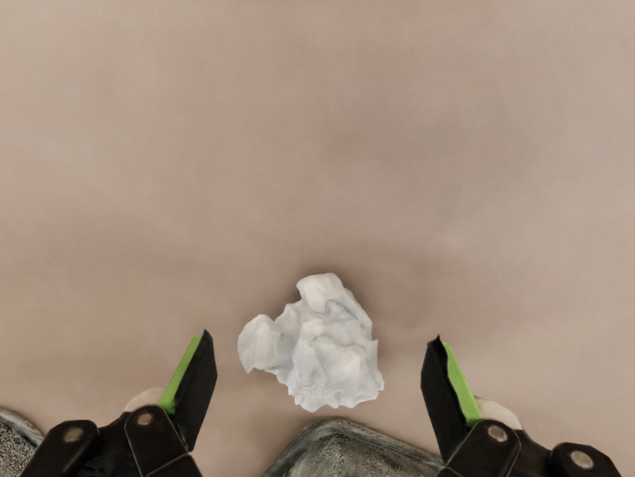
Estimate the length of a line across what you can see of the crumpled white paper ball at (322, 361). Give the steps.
Real size ≈ 4.8 cm
Endpoints: (283, 312), (356, 404)
Size in pixels = √((356 − 283)² + (404 − 312)²) = 117 px
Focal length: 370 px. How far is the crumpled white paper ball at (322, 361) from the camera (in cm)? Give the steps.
Depth = focal length × real size ÷ size in pixels = 370 × 4.8 ÷ 117 = 15.2 cm
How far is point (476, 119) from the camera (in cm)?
13.2
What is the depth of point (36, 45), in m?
0.132
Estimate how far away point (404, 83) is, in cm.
12.8
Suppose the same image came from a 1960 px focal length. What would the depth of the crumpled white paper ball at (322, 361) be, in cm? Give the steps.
Depth = focal length × real size ÷ size in pixels = 1960 × 4.8 ÷ 117 = 80.4 cm
